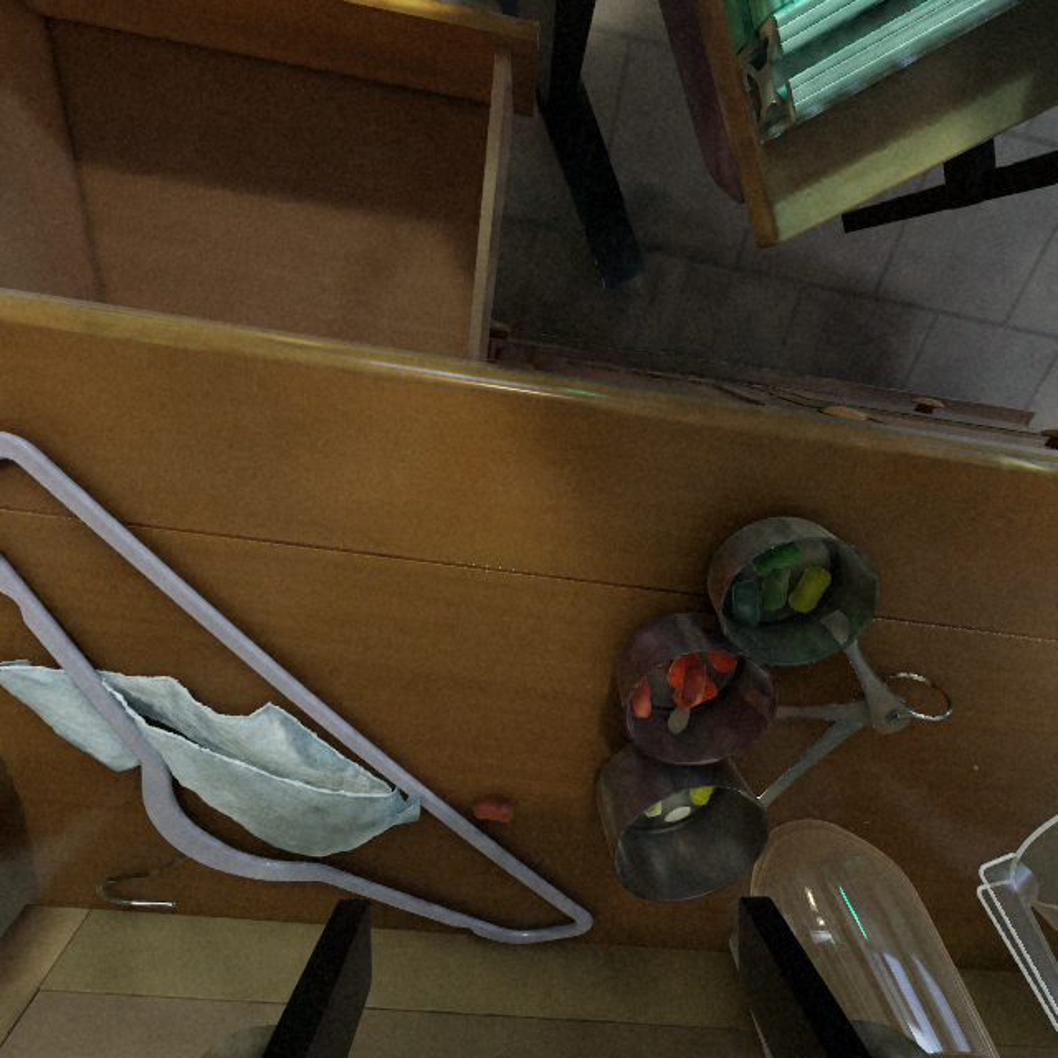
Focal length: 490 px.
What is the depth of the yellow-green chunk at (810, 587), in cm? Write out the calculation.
True span ≈ 2.2 cm
Edges: (796, 609), (823, 568)
Span in the image = √((823 - 796)² + (609 - 568)²) = 49 px
Depth = focal length · true span / span in the image = 490 · 2.2 / 49 = 22.0 cm
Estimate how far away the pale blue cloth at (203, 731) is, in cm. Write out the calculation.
True span ≈ 16.7 cm
Edges: (106, 671), (371, 836)
Span in the image = √((371 - 106)² + (836 - 671)²) = 312 px
Depth = focal length · true span / span in the image = 490 · 16.7 / 312 = 26.2 cm
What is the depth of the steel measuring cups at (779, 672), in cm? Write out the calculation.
True span ≈ 17.1 cm
Edges: (600, 812), (879, 594)
Span in the image = √((879 - 600)² + (812 - 594)²) = 354 px
Depth = focal length · true span / span in the image = 490 · 17.1 / 354 = 23.7 cm
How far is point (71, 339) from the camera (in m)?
0.187
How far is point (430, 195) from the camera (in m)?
0.562
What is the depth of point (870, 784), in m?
0.296
